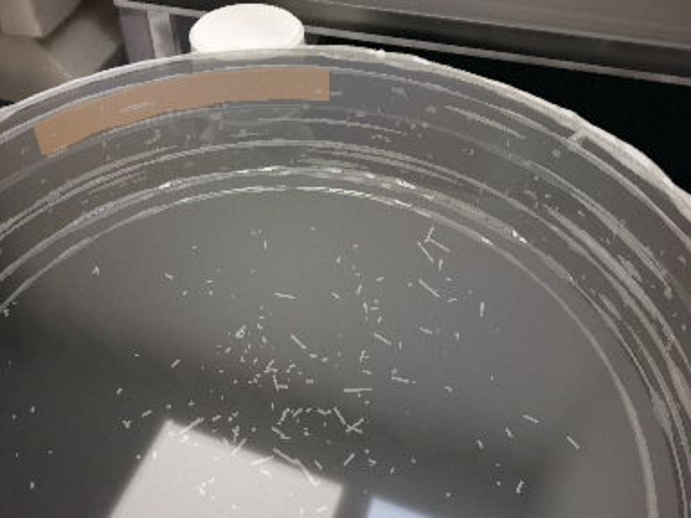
> which one is more distant pixel (x=571, y=40) or pixel (x=29, y=45)
pixel (x=29, y=45)
> Depth reading at pixel (x=515, y=29)? (Unit: cm) A rough figure will do.
about 23 centimetres
> Is pixel (x=474, y=69) or pixel (x=161, y=24) the nearer one?
pixel (x=161, y=24)
> If you stretched a string from pixel (x=571, y=40) straight to pixel (x=515, y=29), how long would it be? (Unit: cm) A rough figure will do.
about 2 centimetres
> Please tell me the depth of pixel (x=522, y=20) as seen from the camera. (Unit: cm) A rough figure will do.
about 24 centimetres
> how far away is pixel (x=373, y=2) from the camera in this shot
(Unit: cm) A rough figure will do.
about 24 centimetres
